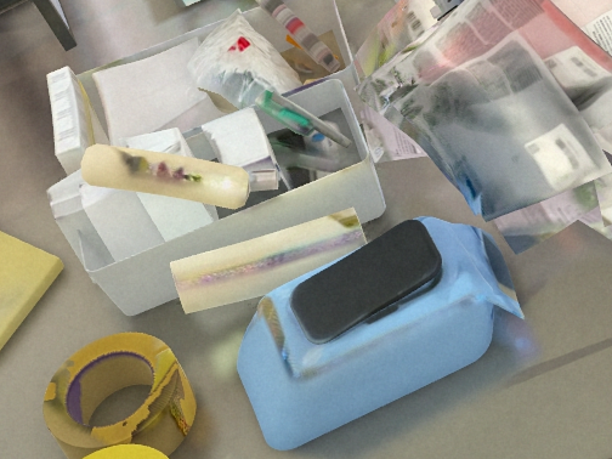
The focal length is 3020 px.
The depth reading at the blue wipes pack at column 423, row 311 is 2.44 metres.
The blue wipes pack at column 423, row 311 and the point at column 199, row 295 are 0.20 metres apart.
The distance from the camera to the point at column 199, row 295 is 2.53 metres.
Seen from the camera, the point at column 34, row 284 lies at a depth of 2.68 metres.
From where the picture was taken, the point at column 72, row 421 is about 2.51 metres away.
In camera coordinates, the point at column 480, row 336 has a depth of 2.45 metres.
